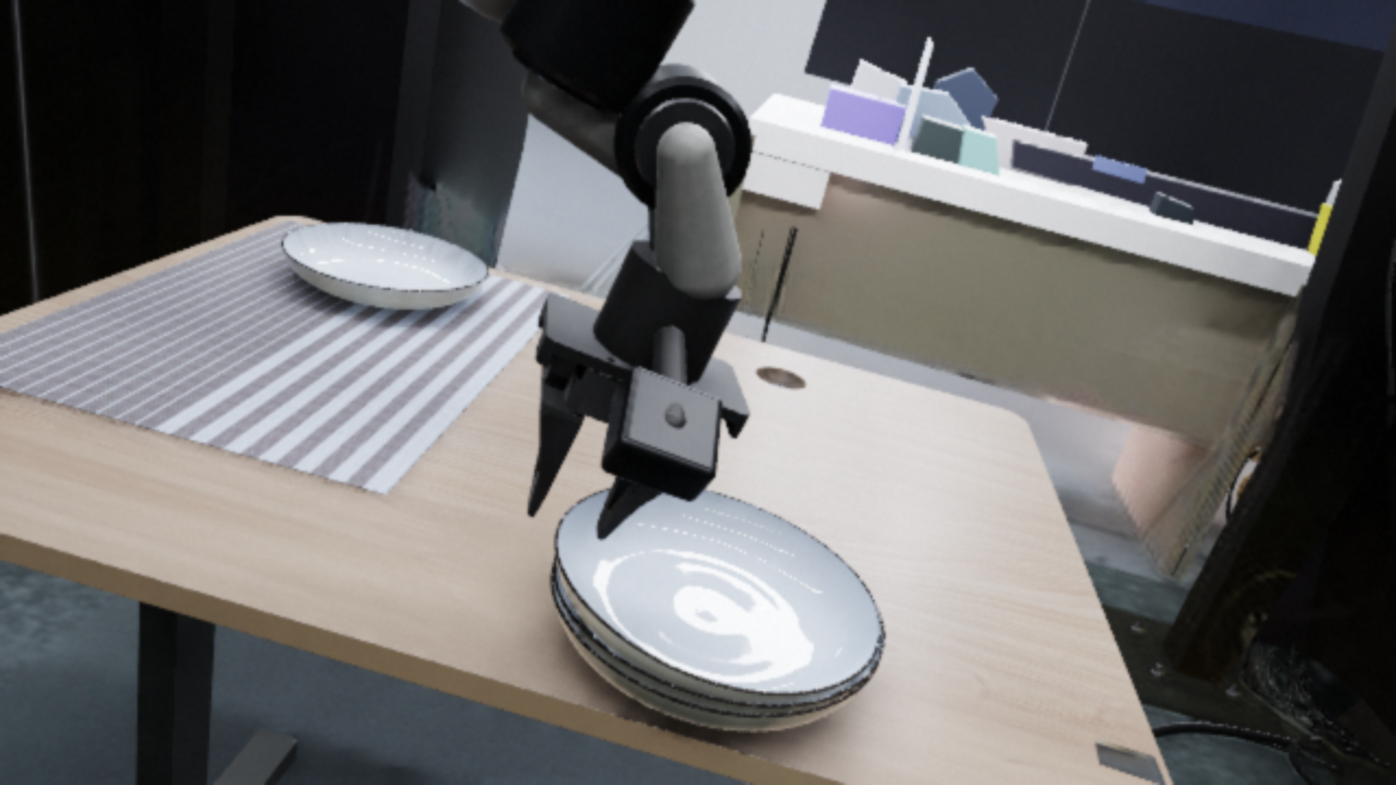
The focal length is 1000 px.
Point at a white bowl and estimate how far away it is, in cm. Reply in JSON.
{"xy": [430, 269], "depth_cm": 97.6}
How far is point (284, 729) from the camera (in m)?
1.290
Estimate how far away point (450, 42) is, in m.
2.099
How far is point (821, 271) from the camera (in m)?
2.191
